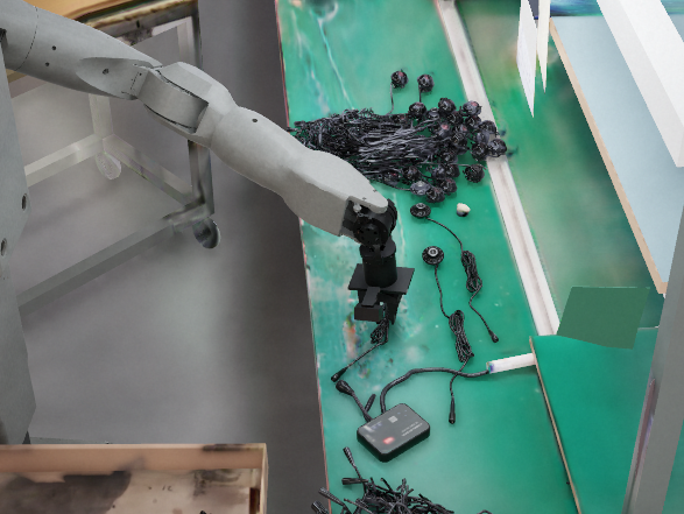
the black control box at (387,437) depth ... 212 cm
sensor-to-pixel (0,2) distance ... 217 cm
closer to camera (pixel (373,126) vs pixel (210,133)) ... pixel (210,133)
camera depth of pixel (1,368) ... 232 cm
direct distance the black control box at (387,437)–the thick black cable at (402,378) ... 15 cm
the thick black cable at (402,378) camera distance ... 223 cm
